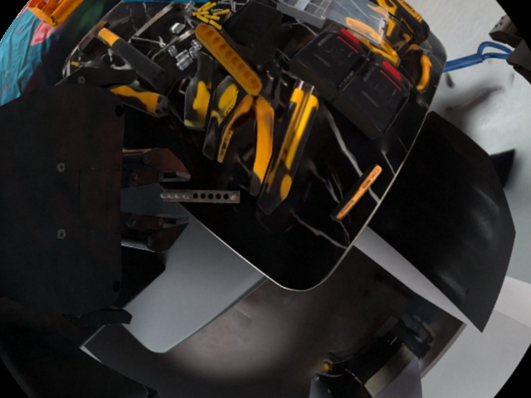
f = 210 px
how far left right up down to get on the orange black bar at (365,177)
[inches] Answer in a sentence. It needs 6.9 in right and 0.9 in up.
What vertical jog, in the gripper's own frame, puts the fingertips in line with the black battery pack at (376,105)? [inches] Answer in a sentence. Shift 3.9 in up.
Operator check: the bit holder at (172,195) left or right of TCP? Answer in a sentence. I'd say left.
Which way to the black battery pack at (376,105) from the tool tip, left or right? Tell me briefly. Should be right.
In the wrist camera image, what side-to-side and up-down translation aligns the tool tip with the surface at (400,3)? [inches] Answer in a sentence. Shift 10.8 in right and 11.7 in up.
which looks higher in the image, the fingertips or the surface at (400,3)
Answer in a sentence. The surface at (400,3) is higher in the image.
